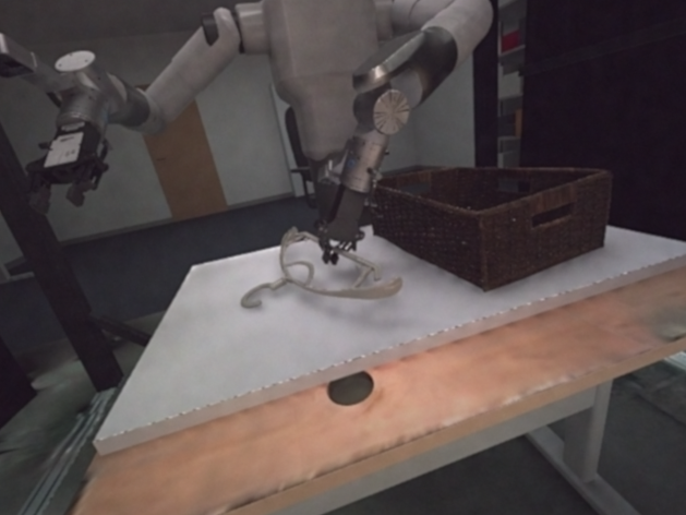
Looking through the camera, the brown woven basket at [539, 230] is about 44.2 cm away.
The light grey plastic clothes hanger at [395, 285] sits 39.0 cm from the camera.
The camera's distance to point [89, 91] comes out to 48.5 cm.
The camera is separated from point [545, 428] by 83.5 cm.
The distance from the camera to point [356, 0] is 71.2 cm.
Comparing point [289, 374] with point [431, 86], the object at greater depth is point [431, 86].
The brown woven basket at [539, 230] lies at a distance from the light grey plastic clothes hanger at [395, 285] of about 22.9 cm.
